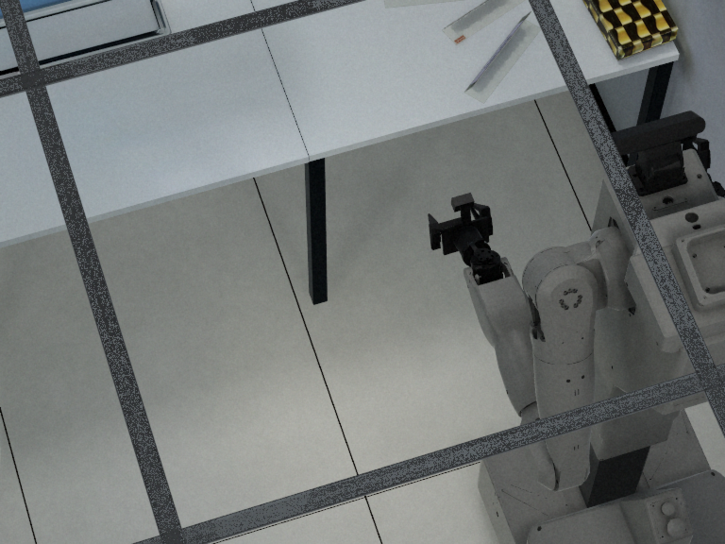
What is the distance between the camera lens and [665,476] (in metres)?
4.84

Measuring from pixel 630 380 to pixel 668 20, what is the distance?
3.653 ft

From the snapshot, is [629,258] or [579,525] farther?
[579,525]

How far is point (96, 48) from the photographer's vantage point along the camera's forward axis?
15.755 feet

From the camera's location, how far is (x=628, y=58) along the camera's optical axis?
4.79 m

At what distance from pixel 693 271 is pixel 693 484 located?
3.952ft

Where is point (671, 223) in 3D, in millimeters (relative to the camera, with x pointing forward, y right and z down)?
(3666, 547, -86)

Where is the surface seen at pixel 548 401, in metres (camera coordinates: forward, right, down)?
(3.905, 0.351, 0.245)

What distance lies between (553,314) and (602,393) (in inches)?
20.13

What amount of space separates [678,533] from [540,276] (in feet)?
2.77

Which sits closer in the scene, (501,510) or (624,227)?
(624,227)

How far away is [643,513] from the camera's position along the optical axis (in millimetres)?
4391

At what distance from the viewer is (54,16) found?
483.7 centimetres

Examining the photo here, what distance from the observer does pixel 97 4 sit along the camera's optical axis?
4854 mm

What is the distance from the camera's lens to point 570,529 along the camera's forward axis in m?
4.61

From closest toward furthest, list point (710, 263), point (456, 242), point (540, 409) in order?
point (710, 263) → point (540, 409) → point (456, 242)

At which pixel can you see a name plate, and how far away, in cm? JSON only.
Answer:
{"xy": [494, 68], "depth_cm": 477.7}

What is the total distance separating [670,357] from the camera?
3.71 m
